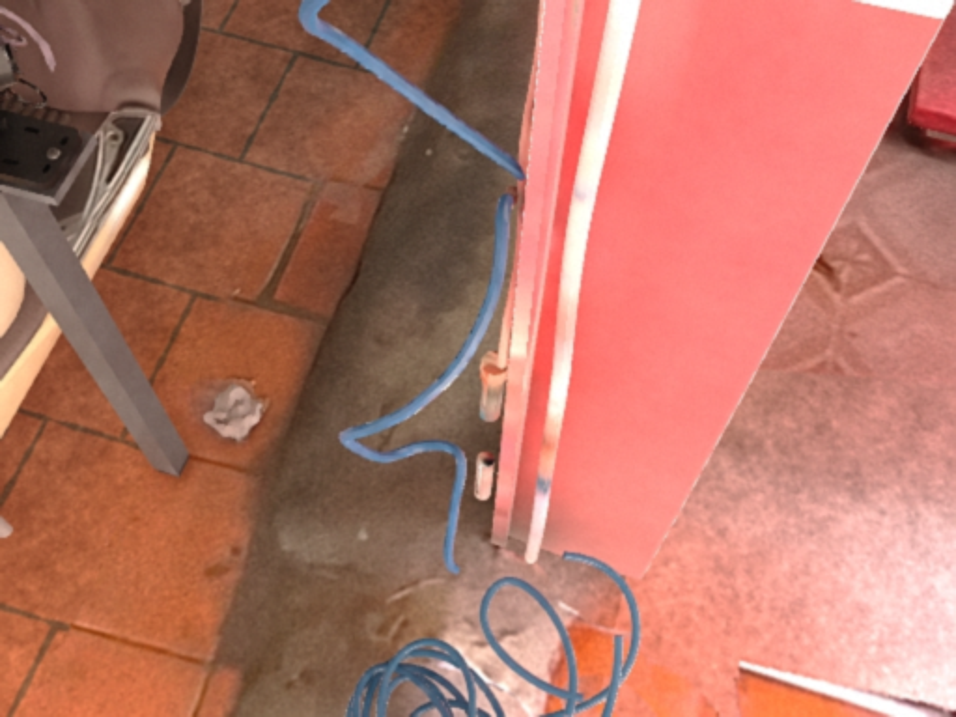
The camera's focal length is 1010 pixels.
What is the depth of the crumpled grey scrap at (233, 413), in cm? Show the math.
True span ≈ 8.0 cm
Endpoints: (218, 431), (249, 396)
Apparent span = √((249 − 218)² + (431 − 396)²) = 47 px
Distance from the camera = focal length × true span / apparent span = 1010 × 8.0 / 47 = 171.9 cm
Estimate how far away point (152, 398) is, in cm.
143.8
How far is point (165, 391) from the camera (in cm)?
169.4
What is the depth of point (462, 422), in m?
1.611
